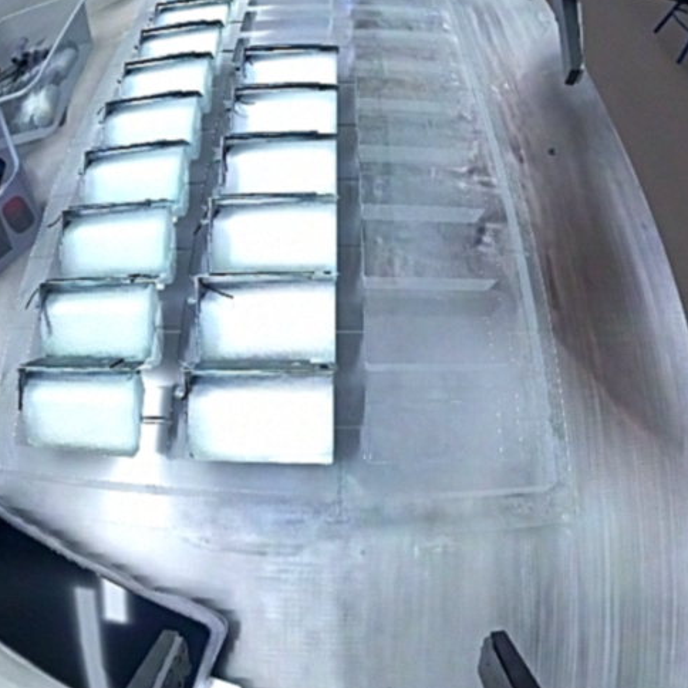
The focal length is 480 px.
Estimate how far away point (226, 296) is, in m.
0.23
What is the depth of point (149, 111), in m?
0.28
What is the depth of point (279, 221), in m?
0.25
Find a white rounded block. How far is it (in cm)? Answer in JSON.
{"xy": [296, 411], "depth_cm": 21.2}
